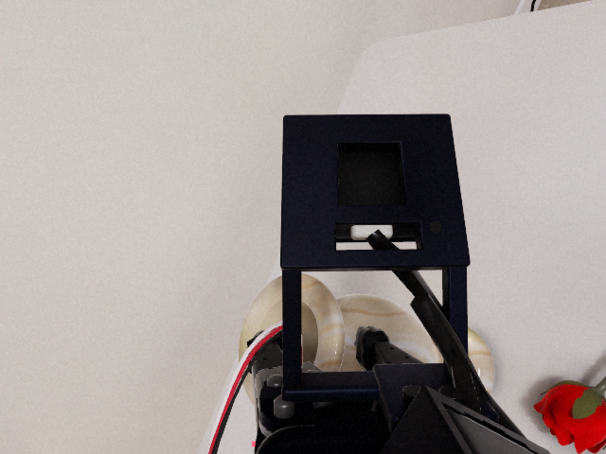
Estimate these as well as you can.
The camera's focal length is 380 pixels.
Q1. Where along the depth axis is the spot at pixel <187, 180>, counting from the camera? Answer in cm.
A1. 75.5 centimetres

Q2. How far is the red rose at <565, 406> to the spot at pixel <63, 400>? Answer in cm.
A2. 83.9 centimetres

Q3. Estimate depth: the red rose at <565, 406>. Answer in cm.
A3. 23.7 centimetres

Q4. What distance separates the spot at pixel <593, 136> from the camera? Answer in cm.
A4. 30.9 centimetres

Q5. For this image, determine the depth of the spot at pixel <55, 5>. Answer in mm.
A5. 558 millimetres

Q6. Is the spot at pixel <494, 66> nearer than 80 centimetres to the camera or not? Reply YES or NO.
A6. YES

